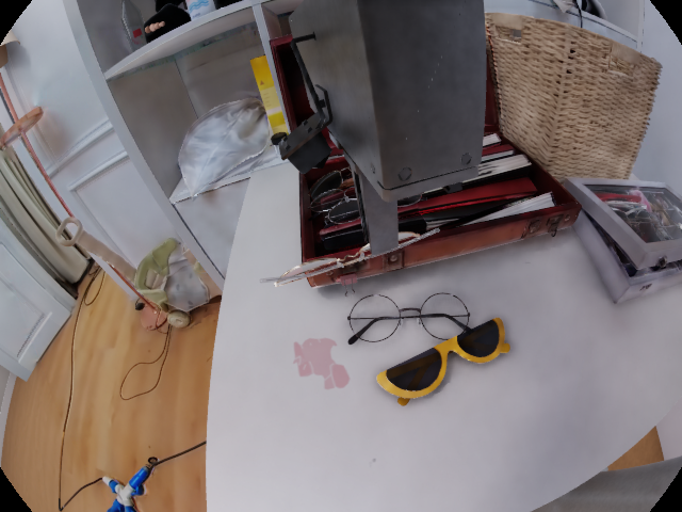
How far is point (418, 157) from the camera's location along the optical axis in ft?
0.291

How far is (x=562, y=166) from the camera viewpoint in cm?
32.8

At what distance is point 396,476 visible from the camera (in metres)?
0.182

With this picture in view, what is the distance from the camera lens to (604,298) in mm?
236

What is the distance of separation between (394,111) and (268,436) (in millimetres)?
278

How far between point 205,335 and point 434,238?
122.9cm

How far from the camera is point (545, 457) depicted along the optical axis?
0.155 metres

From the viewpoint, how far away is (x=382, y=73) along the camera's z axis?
0.217ft

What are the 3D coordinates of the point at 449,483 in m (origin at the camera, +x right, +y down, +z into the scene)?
(0.093, 0.195, 0.167)

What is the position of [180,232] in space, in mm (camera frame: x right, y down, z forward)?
(-433, -65, 659)

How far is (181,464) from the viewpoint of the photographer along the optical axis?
75.5 centimetres

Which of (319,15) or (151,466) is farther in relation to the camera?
(151,466)

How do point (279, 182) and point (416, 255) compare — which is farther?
point (279, 182)

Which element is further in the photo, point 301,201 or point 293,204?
point 293,204

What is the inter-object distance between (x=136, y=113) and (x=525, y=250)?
80.1cm

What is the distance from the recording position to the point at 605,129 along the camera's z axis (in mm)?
270

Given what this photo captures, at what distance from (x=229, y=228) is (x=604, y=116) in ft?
2.764
